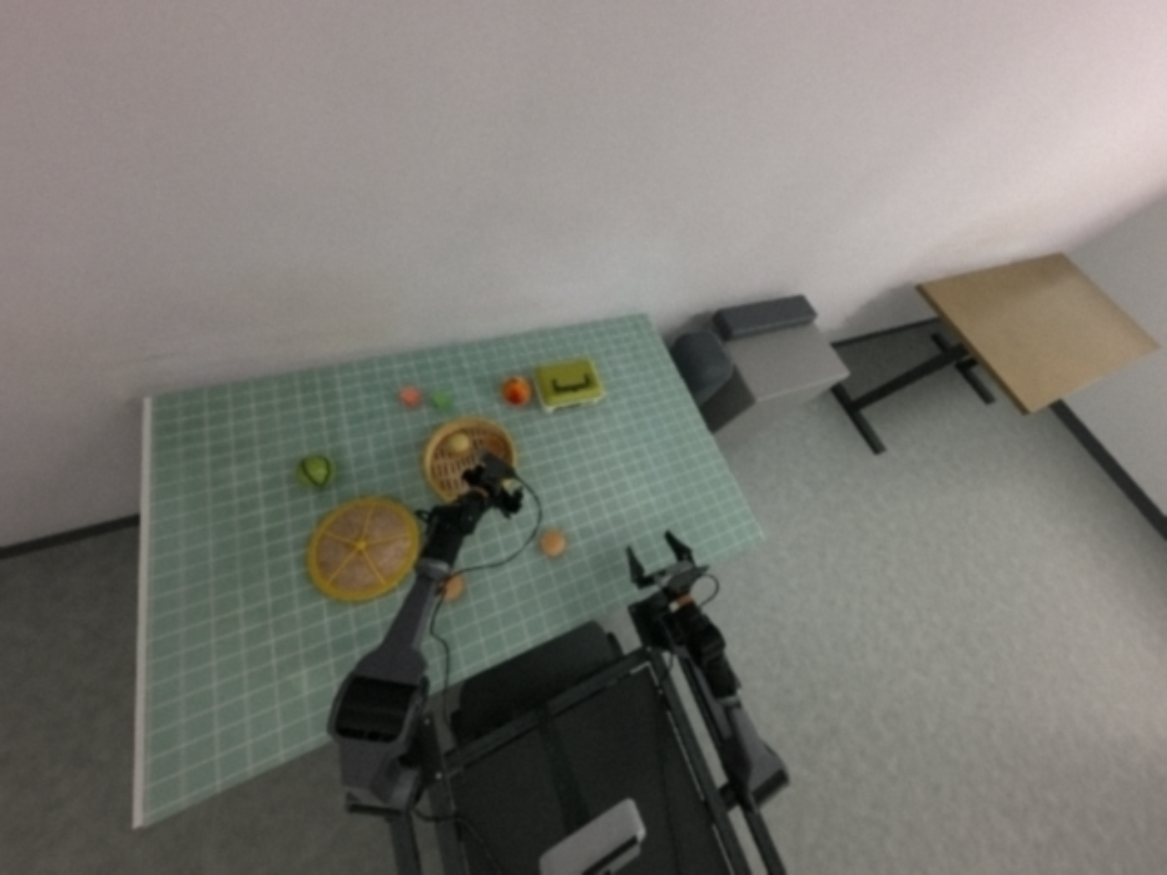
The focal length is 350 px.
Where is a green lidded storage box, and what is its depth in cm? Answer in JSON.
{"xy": [573, 392], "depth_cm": 98.4}
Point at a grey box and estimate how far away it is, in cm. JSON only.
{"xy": [784, 363], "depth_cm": 139.4}
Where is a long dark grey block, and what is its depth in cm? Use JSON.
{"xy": [783, 318], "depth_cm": 140.6}
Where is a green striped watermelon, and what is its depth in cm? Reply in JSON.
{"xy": [307, 471], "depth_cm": 77.7}
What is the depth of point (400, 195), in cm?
65.4
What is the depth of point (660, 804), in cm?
77.7
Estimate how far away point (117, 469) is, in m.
1.04
